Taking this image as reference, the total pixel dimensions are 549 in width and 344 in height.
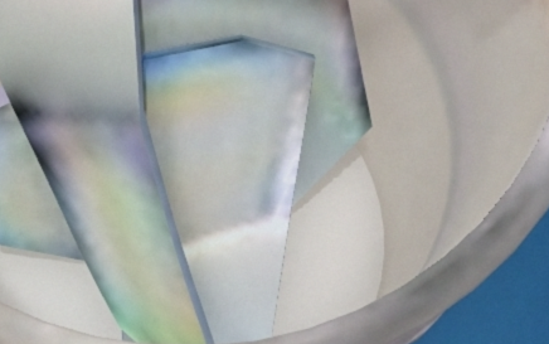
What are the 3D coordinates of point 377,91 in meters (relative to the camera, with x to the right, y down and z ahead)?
(0.012, -0.010, 0.165)

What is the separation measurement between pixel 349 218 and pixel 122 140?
0.041m

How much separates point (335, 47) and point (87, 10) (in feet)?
0.103

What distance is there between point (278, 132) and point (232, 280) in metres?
0.019

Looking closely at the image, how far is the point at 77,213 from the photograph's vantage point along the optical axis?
14.6 centimetres

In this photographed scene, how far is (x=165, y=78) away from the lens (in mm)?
148

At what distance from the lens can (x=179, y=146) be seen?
151 mm

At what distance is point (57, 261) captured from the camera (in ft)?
0.552

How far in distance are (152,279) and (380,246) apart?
0.035m

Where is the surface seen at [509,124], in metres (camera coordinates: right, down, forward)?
(0.021, -0.004, 0.126)

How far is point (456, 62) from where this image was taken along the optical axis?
5.63 inches

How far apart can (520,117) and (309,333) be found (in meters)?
0.032

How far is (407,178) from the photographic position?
162 mm

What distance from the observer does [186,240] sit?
6.14 inches

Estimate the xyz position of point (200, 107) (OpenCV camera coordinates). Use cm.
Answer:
(-0.8, -0.7, 15.0)

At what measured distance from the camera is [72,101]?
0.458 feet

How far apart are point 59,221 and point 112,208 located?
0.017 meters

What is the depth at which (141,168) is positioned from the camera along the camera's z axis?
0.470ft
